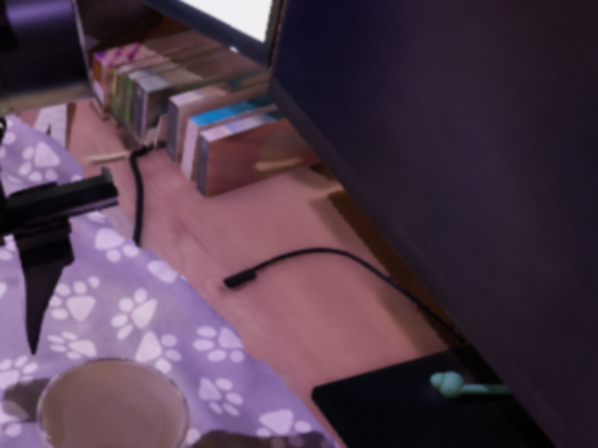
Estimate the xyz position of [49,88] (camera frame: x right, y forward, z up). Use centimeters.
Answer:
(-11.8, 66.0, 6.4)

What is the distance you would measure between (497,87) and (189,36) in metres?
0.441

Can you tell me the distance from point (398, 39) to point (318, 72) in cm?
10.3

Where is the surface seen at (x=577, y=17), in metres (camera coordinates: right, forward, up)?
(0.143, 0.734, 0.106)

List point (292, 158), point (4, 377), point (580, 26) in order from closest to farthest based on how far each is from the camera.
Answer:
point (580, 26), point (4, 377), point (292, 158)

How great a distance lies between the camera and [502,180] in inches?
31.98

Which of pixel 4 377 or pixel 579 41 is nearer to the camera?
pixel 579 41

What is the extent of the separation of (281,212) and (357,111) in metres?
0.198

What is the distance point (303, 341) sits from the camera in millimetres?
1007

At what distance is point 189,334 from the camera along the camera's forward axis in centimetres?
96.5

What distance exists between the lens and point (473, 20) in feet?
2.654

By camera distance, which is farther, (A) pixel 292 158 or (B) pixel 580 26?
(A) pixel 292 158

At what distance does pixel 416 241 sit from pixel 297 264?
18.5cm

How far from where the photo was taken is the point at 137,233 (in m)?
1.061

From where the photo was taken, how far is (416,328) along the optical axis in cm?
103.3

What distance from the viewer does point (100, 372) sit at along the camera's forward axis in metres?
0.846

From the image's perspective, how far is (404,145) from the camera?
2.928ft

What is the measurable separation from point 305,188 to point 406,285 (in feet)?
0.424

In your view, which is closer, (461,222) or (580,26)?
(580,26)

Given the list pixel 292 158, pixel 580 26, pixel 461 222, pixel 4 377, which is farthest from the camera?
pixel 292 158

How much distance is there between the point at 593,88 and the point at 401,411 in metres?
0.307

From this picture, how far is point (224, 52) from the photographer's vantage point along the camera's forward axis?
1.172m

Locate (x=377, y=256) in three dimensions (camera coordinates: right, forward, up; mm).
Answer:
(60, 1087, -25)
